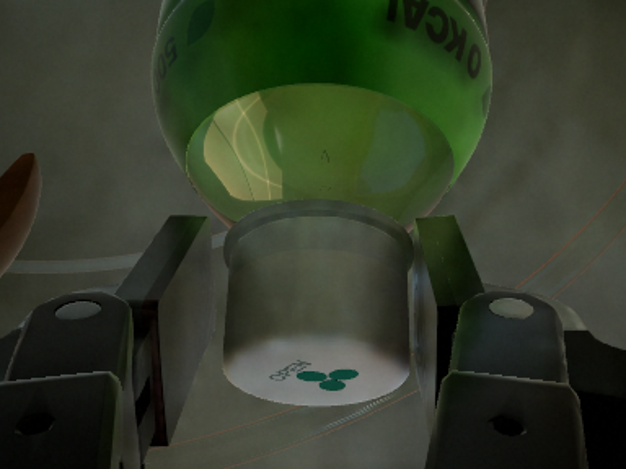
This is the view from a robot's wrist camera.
Comparing how far the spot at pixel x=74, y=429 and the white bottle cap at x=277, y=319 are from the camera, the nearer is the spot at pixel x=74, y=429.
Seen from the camera, the spot at pixel x=618, y=279 lies further off than the spot at pixel x=304, y=272 by about 7.6 cm.
Measured from the camera, the spot at pixel x=255, y=368 is 12.0 cm away.
The z-distance from the camera to the spot at pixel x=419, y=404 is 17.7 cm.
